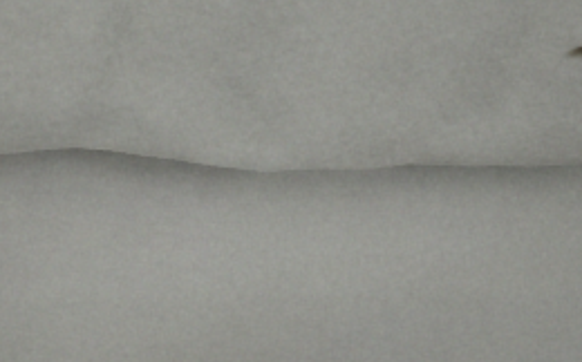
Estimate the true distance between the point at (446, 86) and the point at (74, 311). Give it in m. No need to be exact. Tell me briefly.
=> The estimated distance from the point at (74, 311) to the point at (446, 86) is 0.07 metres.
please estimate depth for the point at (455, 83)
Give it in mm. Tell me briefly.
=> In camera coordinates, the point at (455, 83) has a depth of 177 millimetres.
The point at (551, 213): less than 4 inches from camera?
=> No.
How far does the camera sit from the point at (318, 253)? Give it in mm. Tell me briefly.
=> The point at (318, 253) sits 211 millimetres from the camera.
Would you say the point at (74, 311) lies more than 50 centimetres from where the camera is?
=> No.
